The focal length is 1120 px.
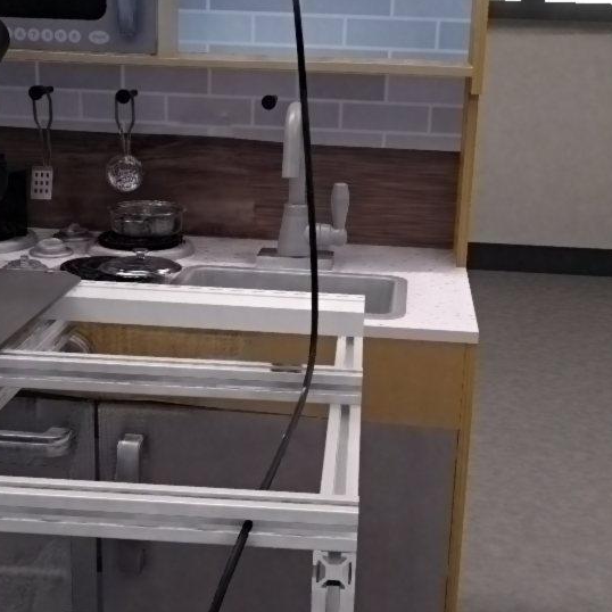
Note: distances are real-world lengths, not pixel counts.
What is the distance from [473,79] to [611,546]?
1071 millimetres

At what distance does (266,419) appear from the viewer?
1.146 meters

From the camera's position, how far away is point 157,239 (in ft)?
4.535

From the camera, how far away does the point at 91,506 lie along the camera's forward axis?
514 millimetres

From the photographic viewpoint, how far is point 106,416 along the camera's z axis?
116.2cm

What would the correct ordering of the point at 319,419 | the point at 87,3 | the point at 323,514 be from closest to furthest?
the point at 323,514, the point at 319,419, the point at 87,3

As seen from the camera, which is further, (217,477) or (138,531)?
(217,477)

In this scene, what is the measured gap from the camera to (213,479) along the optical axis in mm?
1168

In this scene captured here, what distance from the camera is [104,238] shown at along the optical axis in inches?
55.25

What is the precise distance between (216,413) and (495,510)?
3.652 ft

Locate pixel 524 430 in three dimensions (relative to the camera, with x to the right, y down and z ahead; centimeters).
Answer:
(49.8, 28.3, 253.5)

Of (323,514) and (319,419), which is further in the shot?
(319,419)

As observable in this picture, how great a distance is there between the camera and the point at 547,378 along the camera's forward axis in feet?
9.517

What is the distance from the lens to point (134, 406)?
1156mm

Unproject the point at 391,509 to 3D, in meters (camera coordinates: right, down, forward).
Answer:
(0.089, 0.211, 1.158)

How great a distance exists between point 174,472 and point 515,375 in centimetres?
187.0

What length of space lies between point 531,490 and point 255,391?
1.607 metres
